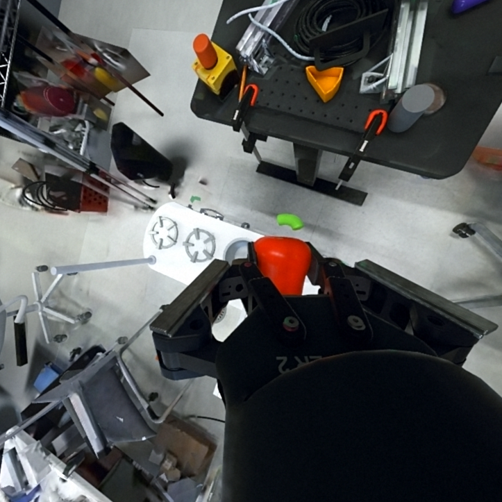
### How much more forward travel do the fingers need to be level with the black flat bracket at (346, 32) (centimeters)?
30.4 centimeters more.

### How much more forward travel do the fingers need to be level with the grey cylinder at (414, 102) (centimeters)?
22.0 centimeters more.

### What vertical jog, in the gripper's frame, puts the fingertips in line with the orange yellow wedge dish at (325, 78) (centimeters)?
It's 22.4 centimeters up.

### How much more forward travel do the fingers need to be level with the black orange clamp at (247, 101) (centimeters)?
36.6 centimeters more.

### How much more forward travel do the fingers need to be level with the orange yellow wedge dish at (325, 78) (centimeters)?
33.5 centimeters more.

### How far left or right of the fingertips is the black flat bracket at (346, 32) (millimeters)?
Close to 158 millimeters to the right.

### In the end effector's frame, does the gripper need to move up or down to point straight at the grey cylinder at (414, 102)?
You'd move up.

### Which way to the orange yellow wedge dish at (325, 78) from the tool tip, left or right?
Should be right.

